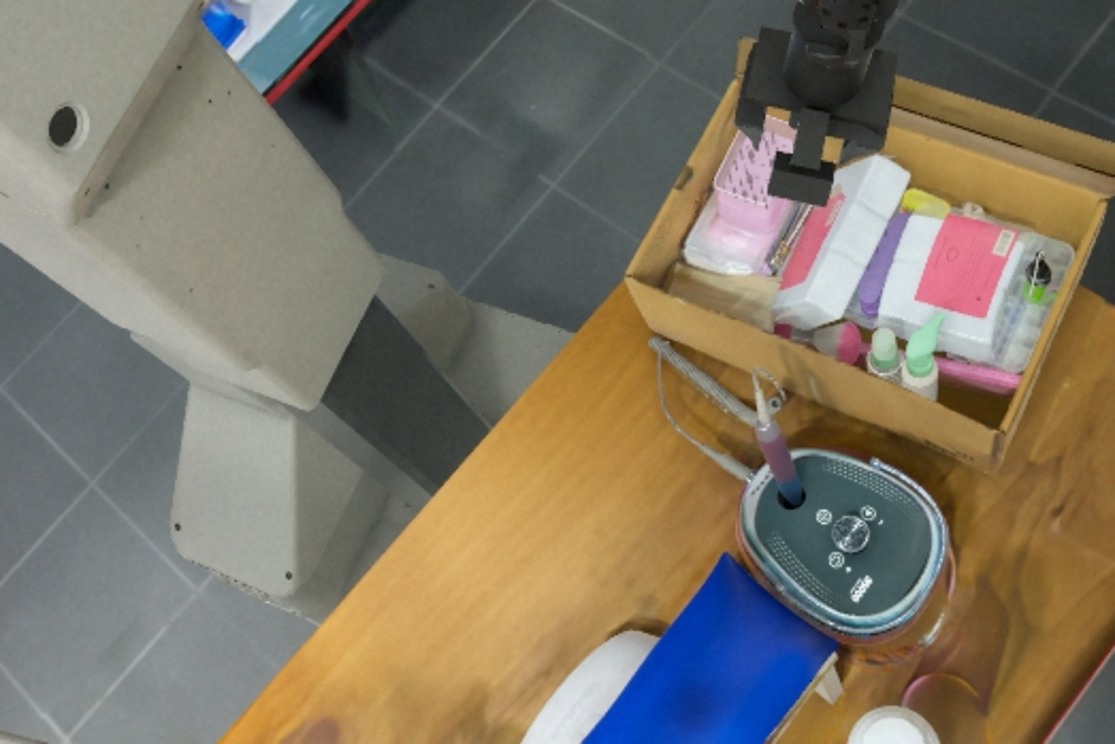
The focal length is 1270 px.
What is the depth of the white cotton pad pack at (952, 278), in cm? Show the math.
Actual size ≈ 9.8 cm
Opposite edges: (893, 261), (1010, 296)
Size in the image = √((1010 - 893)² + (296 - 261)²) = 122 px
Distance from the camera = focal length × actual size / size in the image = 1270 × 9.8 / 122 = 102.0 cm
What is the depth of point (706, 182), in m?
1.149
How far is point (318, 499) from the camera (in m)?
1.617
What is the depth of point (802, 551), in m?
0.974
